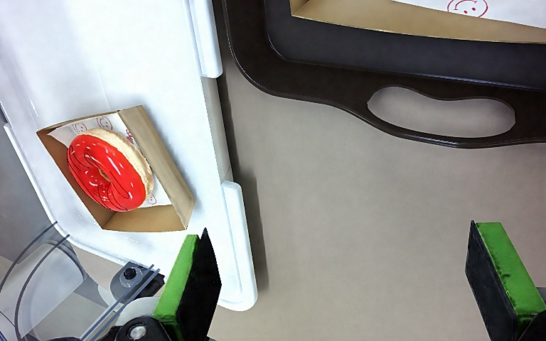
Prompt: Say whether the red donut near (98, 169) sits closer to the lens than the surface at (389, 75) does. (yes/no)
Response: No.

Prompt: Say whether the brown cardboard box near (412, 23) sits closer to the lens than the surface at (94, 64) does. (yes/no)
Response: Yes.

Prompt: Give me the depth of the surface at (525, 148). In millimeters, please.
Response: 275 millimeters.

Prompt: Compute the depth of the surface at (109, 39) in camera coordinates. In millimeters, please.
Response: 386 millimeters.

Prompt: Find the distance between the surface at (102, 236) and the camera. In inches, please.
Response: 22.8 inches.

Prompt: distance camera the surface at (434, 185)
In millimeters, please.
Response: 321 millimeters.

